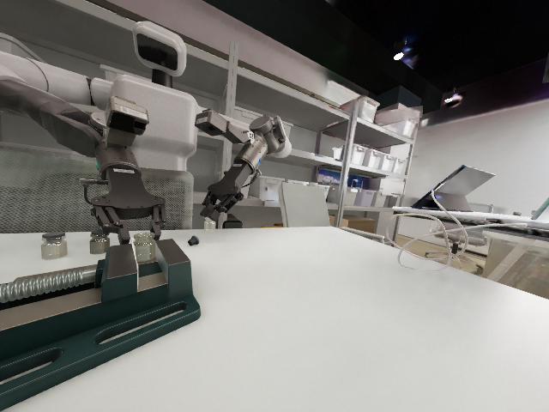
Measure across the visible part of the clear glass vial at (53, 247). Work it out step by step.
Actual size ≈ 2.8 cm
Opposite edges: (52, 238), (55, 259)
Size in pixels = √((55 − 52)² + (259 − 238)²) = 21 px
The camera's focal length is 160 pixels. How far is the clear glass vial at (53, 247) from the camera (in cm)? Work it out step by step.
Distance = focal length × actual size / size in pixels = 160 × 2.8 / 21 = 21.3 cm
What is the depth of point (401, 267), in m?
0.313
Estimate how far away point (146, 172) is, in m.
0.438
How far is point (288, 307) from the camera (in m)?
0.176
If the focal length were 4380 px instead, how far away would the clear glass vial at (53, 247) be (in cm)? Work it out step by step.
Distance = focal length × actual size / size in pixels = 4380 × 2.8 / 21 = 584.0 cm
